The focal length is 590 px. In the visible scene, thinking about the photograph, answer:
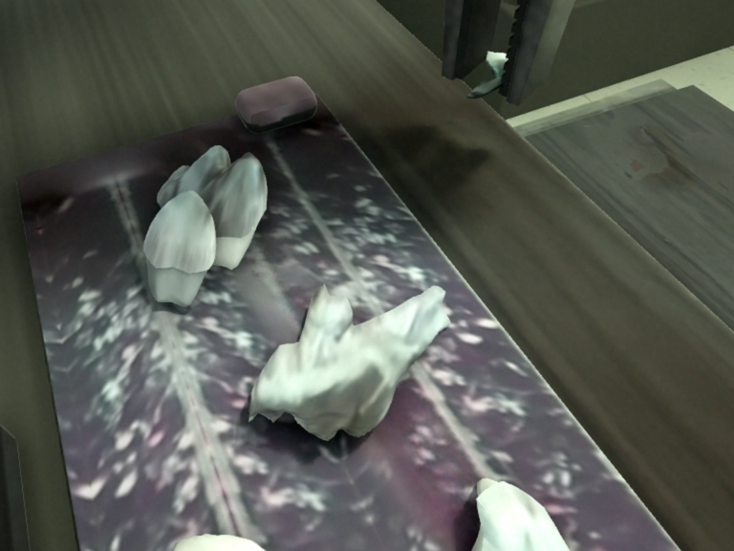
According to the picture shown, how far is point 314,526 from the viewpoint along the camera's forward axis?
134mm

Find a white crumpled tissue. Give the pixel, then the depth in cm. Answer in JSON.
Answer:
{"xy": [358, 359], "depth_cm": 15.2}

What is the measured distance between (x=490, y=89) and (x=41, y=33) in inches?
8.73

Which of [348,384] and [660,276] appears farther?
[660,276]

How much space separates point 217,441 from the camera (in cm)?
14.6

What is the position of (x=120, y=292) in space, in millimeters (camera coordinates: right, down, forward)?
(-75, 5, 175)

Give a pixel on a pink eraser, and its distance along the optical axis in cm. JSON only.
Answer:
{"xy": [263, 110], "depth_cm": 21.5}

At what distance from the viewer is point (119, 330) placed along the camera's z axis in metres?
0.17

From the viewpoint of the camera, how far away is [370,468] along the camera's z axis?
143 mm

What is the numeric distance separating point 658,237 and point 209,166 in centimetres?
27.1

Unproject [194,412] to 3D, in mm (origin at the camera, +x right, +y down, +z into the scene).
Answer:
(-45, 36, 151)

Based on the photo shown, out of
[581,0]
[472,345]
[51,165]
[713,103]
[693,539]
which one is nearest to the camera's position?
[693,539]

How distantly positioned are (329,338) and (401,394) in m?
0.02

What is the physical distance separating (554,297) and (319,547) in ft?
0.33

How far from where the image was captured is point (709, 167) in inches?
15.26

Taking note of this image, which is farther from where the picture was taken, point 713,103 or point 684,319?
point 713,103

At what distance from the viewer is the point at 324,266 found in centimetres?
18.3

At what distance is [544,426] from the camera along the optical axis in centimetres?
15.1

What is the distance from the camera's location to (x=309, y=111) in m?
0.22
